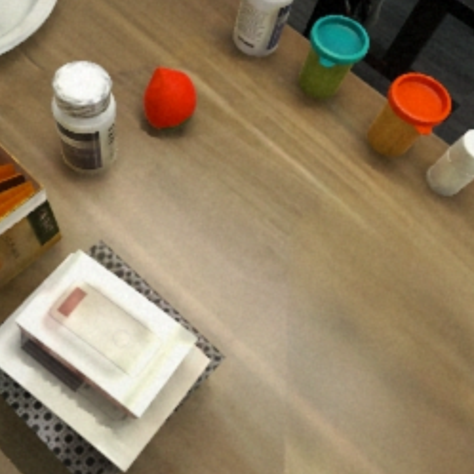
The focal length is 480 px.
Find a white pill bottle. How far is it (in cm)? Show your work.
Position in the image: (96, 136)
Edges: (59, 136), (116, 132)
Span in the image = sqrt((116 - 59)^2 + (136 - 132)^2) = 57 px
Physical span: about 4.3 cm
Depth = focal length * physical span / span in the image = 480 * 4.3 / 57 = 36.2 cm
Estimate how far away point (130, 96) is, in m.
0.435
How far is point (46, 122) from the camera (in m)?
0.415
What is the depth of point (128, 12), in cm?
47.3
